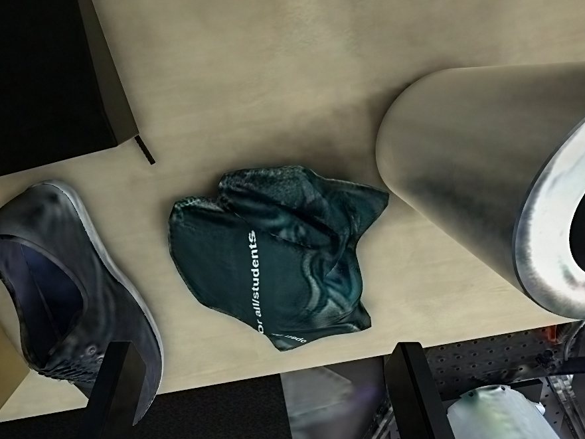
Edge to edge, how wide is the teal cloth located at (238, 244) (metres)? About 0.161 m across.
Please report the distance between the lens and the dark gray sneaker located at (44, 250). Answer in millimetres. Somewhere near 208 mm.
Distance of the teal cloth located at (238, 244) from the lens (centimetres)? Somewhere near 23.2 cm.
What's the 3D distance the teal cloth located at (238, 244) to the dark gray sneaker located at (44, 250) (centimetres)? Straight line: 12.4 cm.
